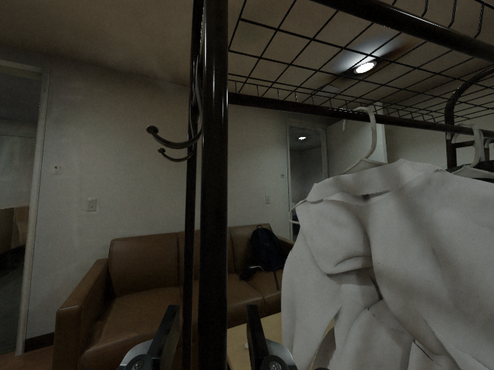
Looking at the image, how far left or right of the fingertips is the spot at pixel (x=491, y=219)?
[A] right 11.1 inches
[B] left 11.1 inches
[A]
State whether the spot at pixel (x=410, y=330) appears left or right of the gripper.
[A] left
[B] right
[B]
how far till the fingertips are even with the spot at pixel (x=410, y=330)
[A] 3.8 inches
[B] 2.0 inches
[A]
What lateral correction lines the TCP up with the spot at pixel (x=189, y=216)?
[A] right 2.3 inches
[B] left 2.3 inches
[B]
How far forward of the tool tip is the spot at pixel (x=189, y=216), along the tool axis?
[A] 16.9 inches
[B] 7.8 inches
[B]
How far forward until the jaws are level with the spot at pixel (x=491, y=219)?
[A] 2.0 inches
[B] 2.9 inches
[A]
